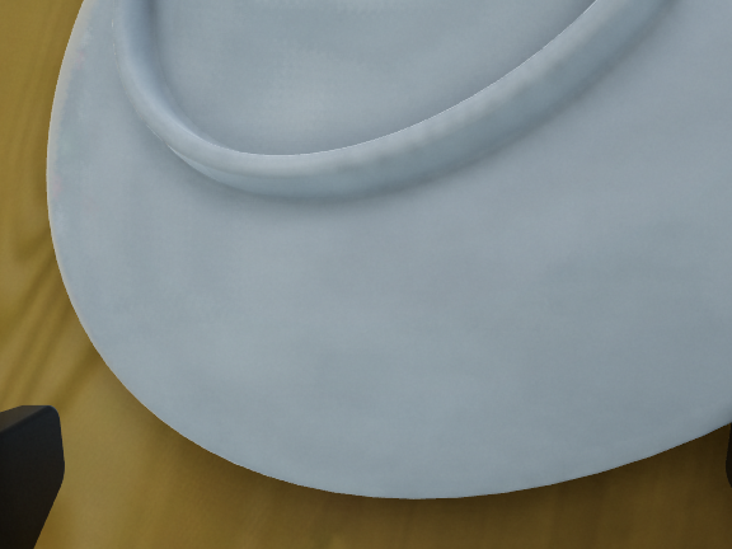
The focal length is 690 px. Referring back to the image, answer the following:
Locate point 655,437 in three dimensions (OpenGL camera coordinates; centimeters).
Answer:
(3.7, -2.1, -8.9)

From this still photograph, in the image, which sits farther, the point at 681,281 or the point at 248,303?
the point at 248,303

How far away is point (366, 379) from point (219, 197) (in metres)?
0.043

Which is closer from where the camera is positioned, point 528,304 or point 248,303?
point 528,304

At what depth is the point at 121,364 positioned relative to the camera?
135mm

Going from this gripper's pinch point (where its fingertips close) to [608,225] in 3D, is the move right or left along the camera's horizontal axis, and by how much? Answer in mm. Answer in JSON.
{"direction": "right", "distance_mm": 28}

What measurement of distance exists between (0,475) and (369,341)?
5.1 cm

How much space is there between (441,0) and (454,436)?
0.067m

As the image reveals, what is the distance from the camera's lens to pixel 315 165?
0.333 feet

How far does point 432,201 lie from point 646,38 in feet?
0.117

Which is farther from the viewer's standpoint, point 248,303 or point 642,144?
point 248,303

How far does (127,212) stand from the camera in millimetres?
135

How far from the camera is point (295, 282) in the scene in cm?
11.0

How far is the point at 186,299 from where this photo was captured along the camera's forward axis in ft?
0.402

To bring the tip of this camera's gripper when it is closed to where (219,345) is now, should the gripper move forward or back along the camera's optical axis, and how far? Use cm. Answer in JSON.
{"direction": "forward", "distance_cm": 2.8}

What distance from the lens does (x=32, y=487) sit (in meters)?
0.079

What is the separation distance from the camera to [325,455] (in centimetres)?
10.7

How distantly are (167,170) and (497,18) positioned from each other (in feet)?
0.216

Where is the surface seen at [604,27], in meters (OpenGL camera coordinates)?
(0.030, 0.031, -0.088)

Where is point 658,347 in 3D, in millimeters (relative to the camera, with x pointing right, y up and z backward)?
(37, -9, -88)

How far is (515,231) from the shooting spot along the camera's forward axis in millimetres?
95

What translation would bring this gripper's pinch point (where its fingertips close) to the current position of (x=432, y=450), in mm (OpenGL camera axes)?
(6, -3, -10)

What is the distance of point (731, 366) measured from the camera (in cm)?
8.6

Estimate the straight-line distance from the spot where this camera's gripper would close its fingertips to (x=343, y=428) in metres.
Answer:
0.017

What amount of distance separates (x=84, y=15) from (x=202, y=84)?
6.9 centimetres
